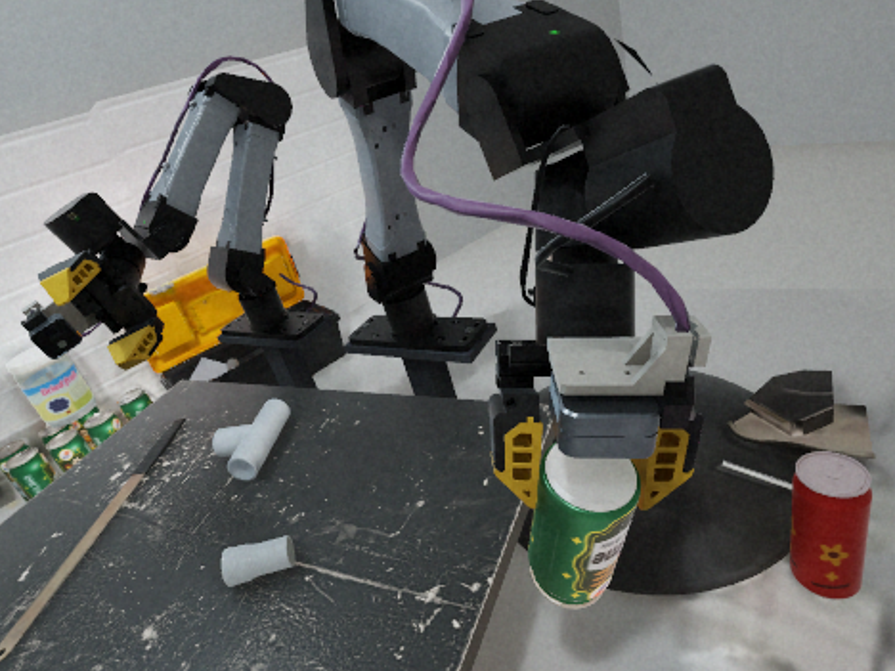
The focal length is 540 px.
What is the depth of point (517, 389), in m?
0.312
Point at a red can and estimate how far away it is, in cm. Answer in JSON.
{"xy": [840, 530], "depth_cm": 47.7}
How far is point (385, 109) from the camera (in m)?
0.517
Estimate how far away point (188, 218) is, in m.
0.771
